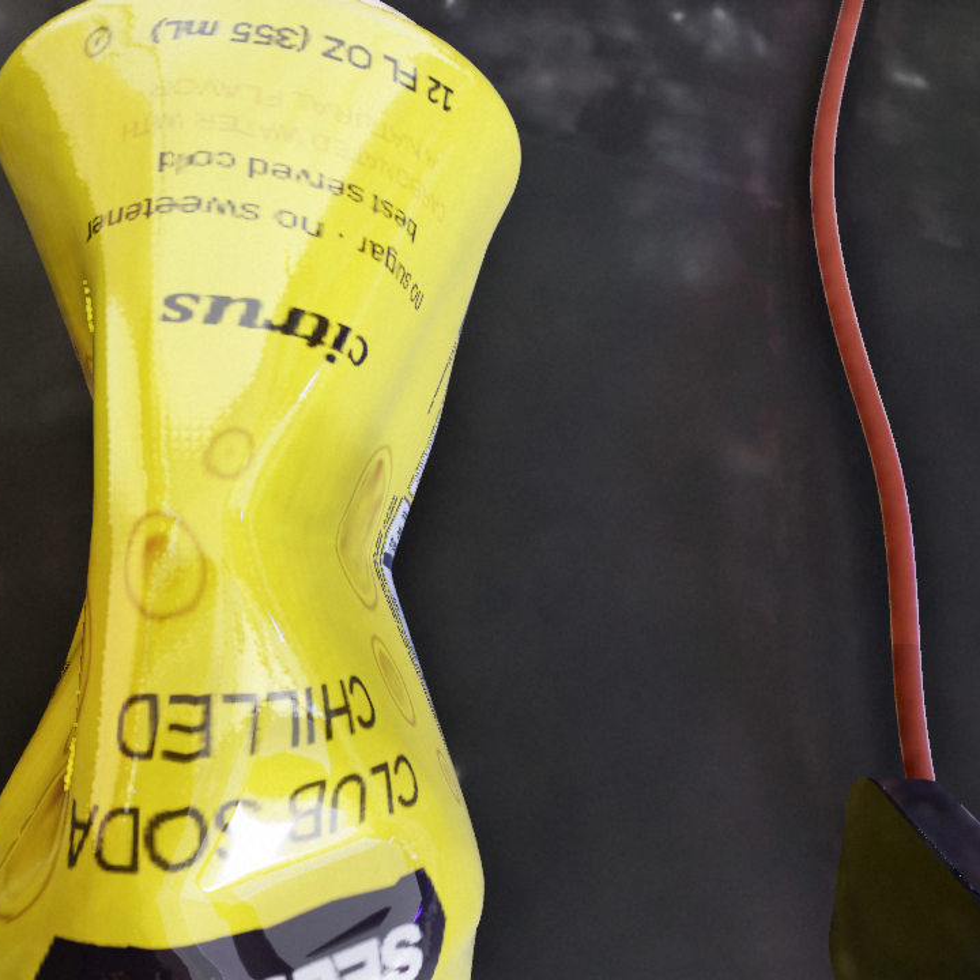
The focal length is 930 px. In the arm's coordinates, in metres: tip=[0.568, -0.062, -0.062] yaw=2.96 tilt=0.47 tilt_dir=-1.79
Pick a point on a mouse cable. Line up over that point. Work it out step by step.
Mouse cable: at (905, 621)
Going straight down, the gripper lands at: (373, 763)
Offset right in the image ~ 0.078 m
Offset up in the image ~ 0.020 m
Image right, in the arm's axes = (cos(yaw), sin(yaw)) = (cos(2.96), sin(2.96)) = (-0.984, 0.181)
Image up, in the arm's axes = (-sin(yaw), cos(yaw)) = (-0.181, -0.984)
Move = offset right * image right + offset up * image up = 0.078 * (-0.984, 0.181) + 0.020 * (-0.181, -0.984) = (-0.080, -0.006) m
Goal = tip + move = (0.568, -0.062) + (-0.080, -0.006) = (0.488, -0.068) m
Length of the move = sqrt((-0.080)**2 + (-0.006)**2) = 0.080 m
Lined up before moving (within 0.02 m)? 0.080 >= 0.02, so no
